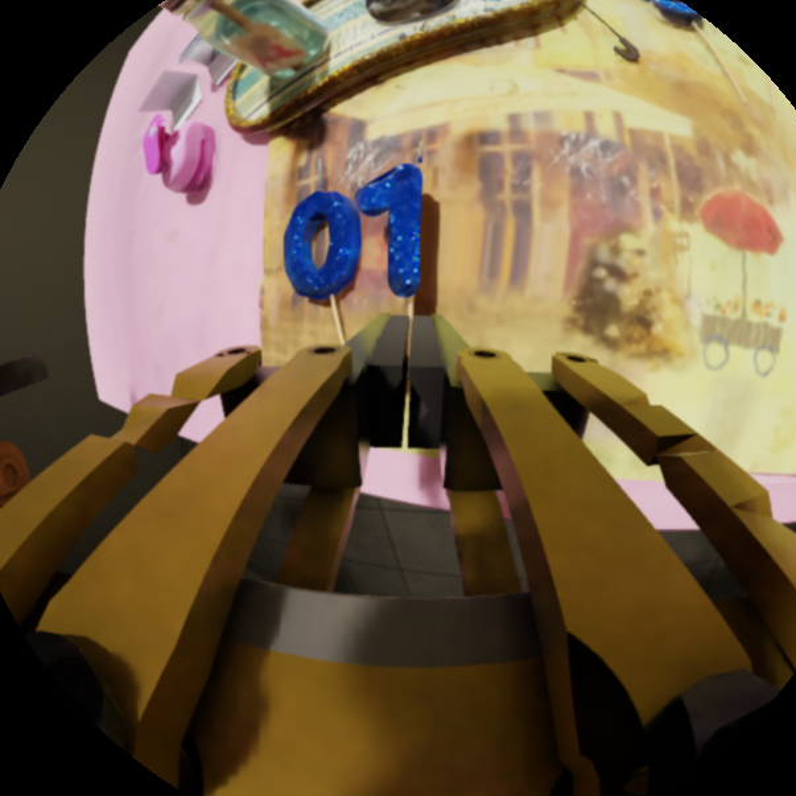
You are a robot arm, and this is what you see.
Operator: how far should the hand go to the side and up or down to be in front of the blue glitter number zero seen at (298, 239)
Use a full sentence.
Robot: To line the gripper up with the blue glitter number zero seen at (298, 239), it should move 57 millimeters to the left and 47 millimeters up.
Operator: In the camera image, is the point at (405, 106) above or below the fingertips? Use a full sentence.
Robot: In the camera image, the point at (405, 106) is above the fingertips.
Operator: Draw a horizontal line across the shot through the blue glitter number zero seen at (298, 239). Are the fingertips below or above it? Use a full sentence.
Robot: In the shot, the fingertips are below the blue glitter number zero seen at (298, 239).
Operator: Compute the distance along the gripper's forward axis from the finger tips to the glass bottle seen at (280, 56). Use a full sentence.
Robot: The approach depth from the fingertips to the glass bottle seen at (280, 56) is about 34 millimeters.
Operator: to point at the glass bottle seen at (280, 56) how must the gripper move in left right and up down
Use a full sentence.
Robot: For the TCP to aim directly at the glass bottle seen at (280, 56), the required in-plane correction is 74 millimeters to the left and 167 millimeters up.
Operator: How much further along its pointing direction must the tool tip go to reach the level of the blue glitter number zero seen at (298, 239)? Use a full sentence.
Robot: The approach depth from the fingertips to the blue glitter number zero seen at (298, 239) is about 32 millimeters.
